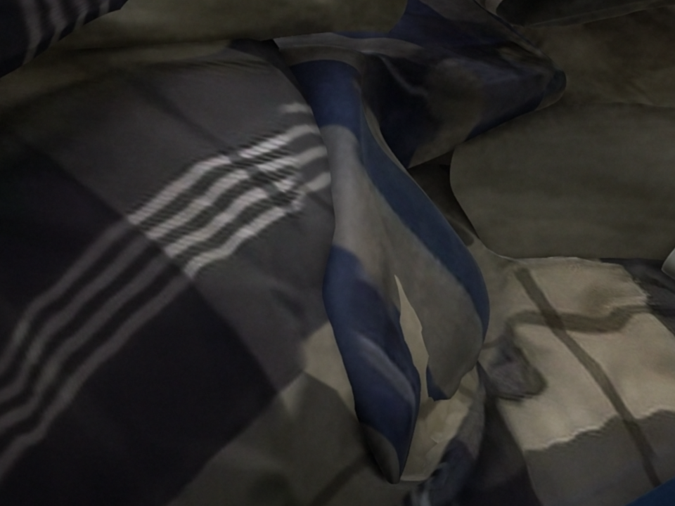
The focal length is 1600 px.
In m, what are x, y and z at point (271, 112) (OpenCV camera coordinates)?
(-0.031, -0.066, 0.748)

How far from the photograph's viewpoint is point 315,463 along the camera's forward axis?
680mm

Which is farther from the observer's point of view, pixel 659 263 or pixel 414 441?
pixel 659 263

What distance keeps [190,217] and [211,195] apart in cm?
1.9

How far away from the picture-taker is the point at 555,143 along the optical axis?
0.949 meters

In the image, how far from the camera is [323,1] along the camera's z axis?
31.53 inches

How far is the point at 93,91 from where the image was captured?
0.706 metres

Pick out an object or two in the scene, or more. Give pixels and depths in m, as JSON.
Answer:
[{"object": "crumpled blue patterned cloth", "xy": [371, 131], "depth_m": 0.830}]

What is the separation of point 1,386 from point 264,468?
122mm

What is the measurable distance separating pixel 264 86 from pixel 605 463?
251mm

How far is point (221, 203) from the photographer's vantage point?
692 millimetres

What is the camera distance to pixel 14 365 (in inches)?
23.78

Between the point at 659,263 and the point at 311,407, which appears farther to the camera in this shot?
the point at 659,263

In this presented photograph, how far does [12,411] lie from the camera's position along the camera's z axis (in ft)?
1.970

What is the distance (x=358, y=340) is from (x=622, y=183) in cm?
31.4

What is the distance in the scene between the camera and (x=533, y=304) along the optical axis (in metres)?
0.876

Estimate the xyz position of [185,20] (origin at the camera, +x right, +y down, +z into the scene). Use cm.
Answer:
(-7.1, -11.0, 75.4)

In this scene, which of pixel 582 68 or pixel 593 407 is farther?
pixel 582 68
